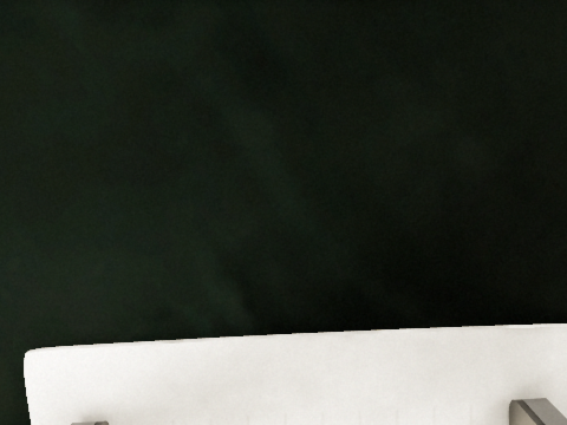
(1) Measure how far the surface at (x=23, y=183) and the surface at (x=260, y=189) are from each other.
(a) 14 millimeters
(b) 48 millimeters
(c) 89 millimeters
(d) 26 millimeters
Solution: b
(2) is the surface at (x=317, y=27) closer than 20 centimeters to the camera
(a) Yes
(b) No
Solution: a
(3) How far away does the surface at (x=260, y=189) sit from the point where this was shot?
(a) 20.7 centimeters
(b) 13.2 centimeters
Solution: b
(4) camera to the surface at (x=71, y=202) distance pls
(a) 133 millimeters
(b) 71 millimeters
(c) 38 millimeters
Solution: a
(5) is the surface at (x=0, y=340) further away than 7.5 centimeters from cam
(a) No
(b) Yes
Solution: b
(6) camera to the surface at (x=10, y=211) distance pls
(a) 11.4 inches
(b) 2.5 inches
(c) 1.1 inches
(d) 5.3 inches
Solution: d
